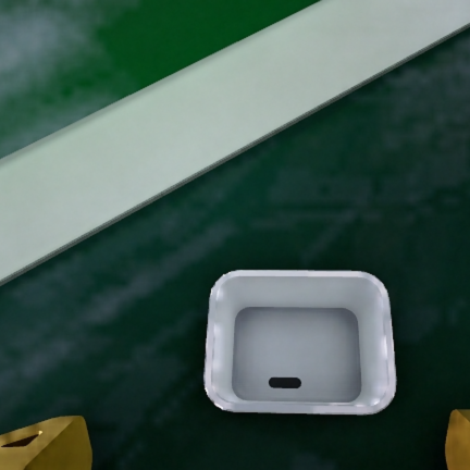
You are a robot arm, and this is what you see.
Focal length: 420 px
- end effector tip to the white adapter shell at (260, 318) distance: 3 cm
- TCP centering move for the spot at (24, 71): 10 cm to the left, then 7 cm up
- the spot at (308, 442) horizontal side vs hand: right
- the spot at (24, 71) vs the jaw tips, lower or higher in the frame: higher
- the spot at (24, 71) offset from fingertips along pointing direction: 11 cm
